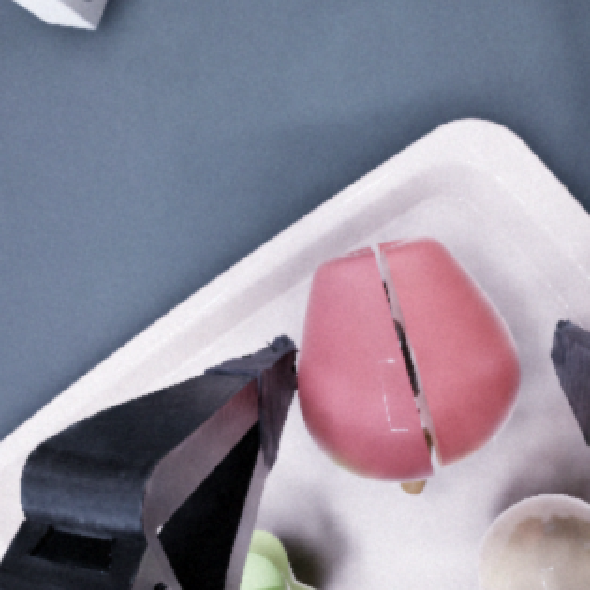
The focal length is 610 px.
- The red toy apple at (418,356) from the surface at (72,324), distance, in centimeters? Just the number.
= 11.5
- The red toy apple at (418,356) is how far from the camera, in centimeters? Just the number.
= 11.3
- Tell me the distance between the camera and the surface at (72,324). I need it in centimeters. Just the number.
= 18.2
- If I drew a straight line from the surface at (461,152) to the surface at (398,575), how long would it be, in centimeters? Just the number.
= 12.2
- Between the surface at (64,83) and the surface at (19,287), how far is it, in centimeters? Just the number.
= 6.6
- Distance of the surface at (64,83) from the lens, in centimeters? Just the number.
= 17.9
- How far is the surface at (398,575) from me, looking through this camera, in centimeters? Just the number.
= 16.6
